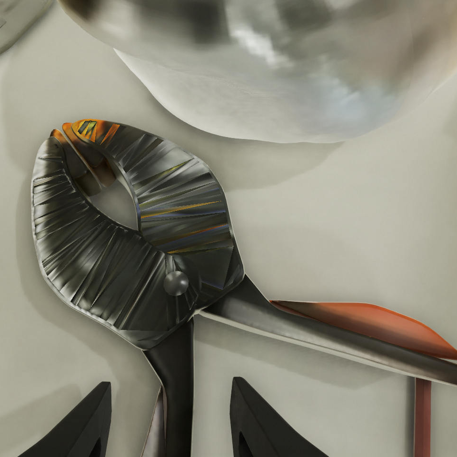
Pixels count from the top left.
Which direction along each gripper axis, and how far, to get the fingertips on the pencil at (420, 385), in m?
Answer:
Move 0.094 metres right, 0.013 metres down and 0.018 metres forward.
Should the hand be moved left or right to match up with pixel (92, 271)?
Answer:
That's left.
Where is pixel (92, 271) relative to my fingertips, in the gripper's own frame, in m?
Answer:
The hand-frame displacement from the fingertips to pixel (92, 271) is 0.027 metres left, 0.034 metres up and 0.018 metres forward.
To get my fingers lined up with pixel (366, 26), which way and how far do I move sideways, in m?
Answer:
I'd say 0.055 metres right.
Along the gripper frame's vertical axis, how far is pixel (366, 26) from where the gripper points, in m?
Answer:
The TCP, moving up or down in the gripper's frame to center on pixel (366, 26), needs to go 0.107 metres up.
